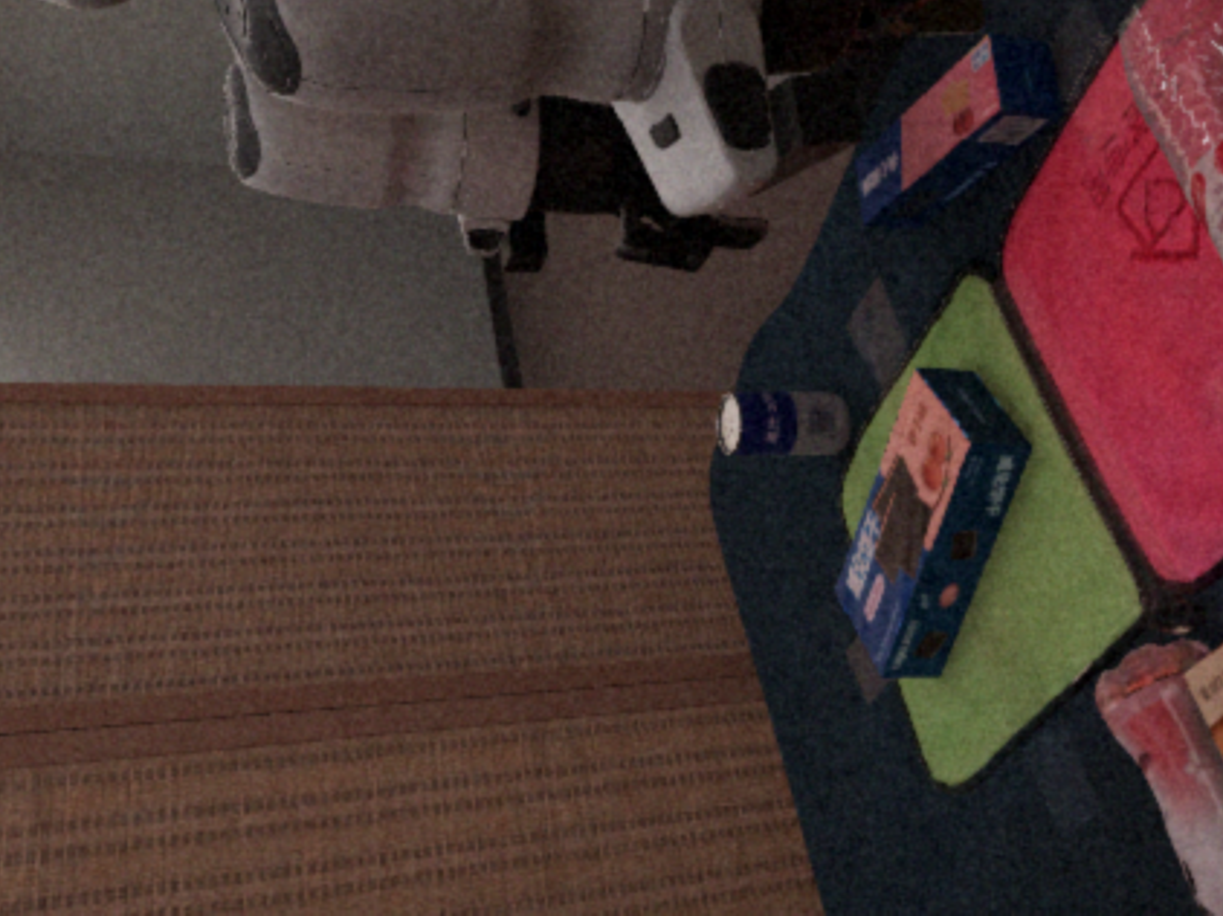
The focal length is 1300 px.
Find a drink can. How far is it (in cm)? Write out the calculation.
Pixel: (815, 430)
Edge pixels: (716, 423), (849, 423)
Size in pixels = 849 - 716 = 133 px
Physical size ≈ 11.3 cm
Distance = focal length * physical size / size in pixels = 1300 * 11.3 / 133 = 110.5 cm
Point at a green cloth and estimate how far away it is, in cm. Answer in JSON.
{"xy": [1027, 671], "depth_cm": 86.6}
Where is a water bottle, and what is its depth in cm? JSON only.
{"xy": [1195, 108], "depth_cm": 63.2}
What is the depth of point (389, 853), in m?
1.348
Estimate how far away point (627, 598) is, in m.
1.627
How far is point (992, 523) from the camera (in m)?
0.890
